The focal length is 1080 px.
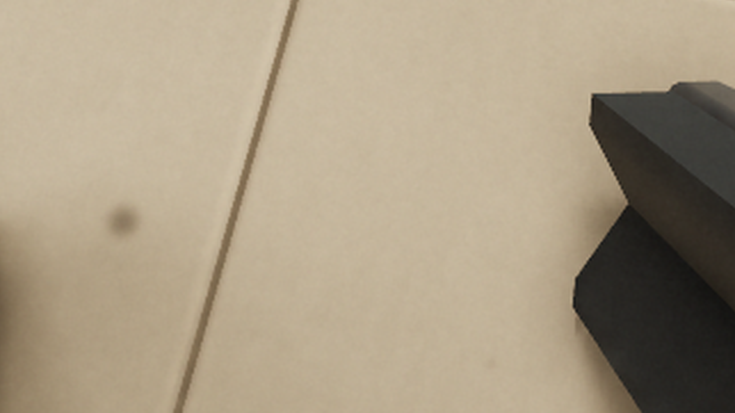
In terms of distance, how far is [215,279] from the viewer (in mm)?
107

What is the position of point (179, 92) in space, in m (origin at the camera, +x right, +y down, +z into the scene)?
(-0.020, -0.012, 0.115)

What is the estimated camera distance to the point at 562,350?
0.353 feet

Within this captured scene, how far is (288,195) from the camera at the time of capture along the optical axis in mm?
111

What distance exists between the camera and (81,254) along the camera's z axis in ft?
0.351

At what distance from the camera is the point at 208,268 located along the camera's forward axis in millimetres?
108

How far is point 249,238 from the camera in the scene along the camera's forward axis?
109 mm

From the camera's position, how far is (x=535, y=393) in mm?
106

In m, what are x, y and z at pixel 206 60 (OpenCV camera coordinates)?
(-0.018, -0.016, 0.116)

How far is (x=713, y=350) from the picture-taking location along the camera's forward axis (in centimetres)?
8.2

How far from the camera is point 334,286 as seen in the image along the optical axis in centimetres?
10.8

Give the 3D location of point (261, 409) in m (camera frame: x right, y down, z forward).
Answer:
(-0.010, 0.020, 0.103)
